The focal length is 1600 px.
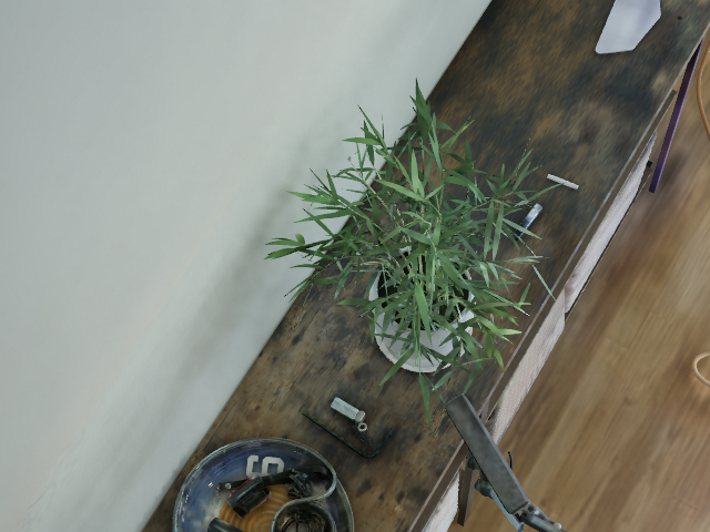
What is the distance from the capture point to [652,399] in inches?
134.01

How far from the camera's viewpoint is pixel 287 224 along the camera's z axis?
95.97 inches

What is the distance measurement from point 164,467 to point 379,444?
0.348m

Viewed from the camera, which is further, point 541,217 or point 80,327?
point 541,217

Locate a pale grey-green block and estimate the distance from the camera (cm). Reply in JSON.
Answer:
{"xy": [342, 407], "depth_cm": 256.7}

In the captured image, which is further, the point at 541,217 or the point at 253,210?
the point at 541,217

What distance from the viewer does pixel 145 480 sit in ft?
7.835

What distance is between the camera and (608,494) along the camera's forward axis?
3.310 meters

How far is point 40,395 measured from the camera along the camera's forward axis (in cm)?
186.2

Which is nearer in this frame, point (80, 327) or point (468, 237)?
point (80, 327)

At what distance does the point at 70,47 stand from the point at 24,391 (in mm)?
466

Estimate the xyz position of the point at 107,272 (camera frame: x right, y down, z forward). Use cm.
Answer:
(-28.9, 0.7, 187.2)

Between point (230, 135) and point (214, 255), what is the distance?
0.736 feet

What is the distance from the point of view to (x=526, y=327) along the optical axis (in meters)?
2.649

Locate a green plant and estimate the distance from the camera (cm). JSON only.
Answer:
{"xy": [424, 278], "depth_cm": 225.5}

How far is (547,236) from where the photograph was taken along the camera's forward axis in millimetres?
2725

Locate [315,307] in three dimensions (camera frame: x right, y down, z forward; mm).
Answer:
(-66, 69, 2668)

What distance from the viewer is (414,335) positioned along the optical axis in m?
2.223

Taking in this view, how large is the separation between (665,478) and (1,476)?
180.9cm
